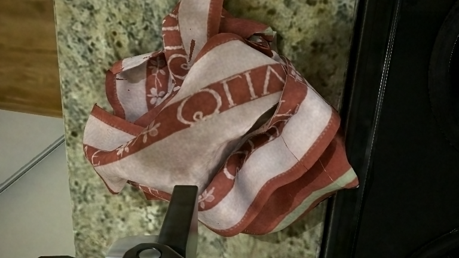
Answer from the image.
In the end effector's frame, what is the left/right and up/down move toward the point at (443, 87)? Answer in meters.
Move 0.116 meters right and 0.013 meters down.
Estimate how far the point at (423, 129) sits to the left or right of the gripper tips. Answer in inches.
Roughly 4.3 inches right for the point at (423, 129).
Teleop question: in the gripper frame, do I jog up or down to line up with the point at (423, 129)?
It's down in the gripper's frame.
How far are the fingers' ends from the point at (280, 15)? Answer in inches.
I estimate 11.7 inches.
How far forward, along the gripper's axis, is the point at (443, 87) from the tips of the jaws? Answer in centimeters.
About 21.5 centimeters along the axis.
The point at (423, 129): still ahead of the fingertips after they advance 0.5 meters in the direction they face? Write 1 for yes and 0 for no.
0
